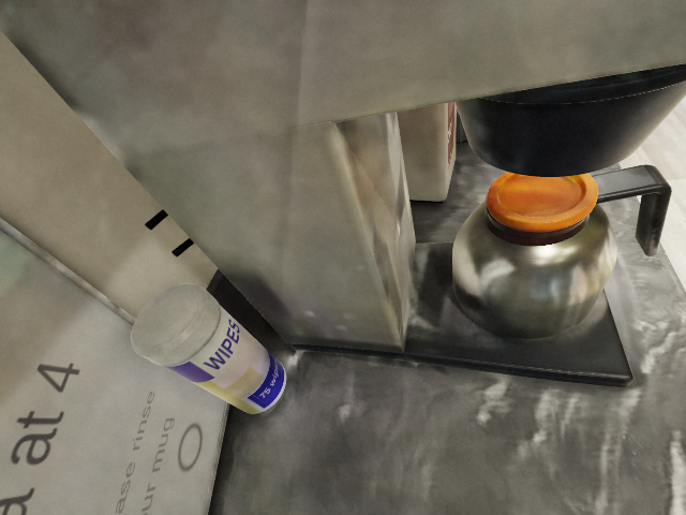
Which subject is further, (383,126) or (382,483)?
(382,483)

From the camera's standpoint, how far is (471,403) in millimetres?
383

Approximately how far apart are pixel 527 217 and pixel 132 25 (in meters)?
0.321

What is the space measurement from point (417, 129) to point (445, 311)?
285 mm

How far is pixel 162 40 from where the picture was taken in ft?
0.560

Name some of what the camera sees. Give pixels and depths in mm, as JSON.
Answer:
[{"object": "steel coffee pot", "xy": [531, 266], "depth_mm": 317}, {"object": "wipes canister", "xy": [225, 369], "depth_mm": 354}]

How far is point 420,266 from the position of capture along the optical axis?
0.503 meters

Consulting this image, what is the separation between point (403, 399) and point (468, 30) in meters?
0.384

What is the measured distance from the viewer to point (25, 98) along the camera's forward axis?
284 millimetres

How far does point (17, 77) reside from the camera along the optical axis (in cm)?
28.0

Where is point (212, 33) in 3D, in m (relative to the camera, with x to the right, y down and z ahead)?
(-0.064, -0.110, 0.163)

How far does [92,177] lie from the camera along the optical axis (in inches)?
13.13

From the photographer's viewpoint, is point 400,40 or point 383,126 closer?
point 400,40

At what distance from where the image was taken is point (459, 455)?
0.354 m

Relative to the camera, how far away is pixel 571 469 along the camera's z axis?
0.320 metres

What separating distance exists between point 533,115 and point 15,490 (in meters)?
0.423

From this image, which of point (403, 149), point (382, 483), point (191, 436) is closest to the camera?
point (382, 483)

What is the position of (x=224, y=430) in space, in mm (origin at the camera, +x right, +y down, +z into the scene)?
(-157, 231, 443)
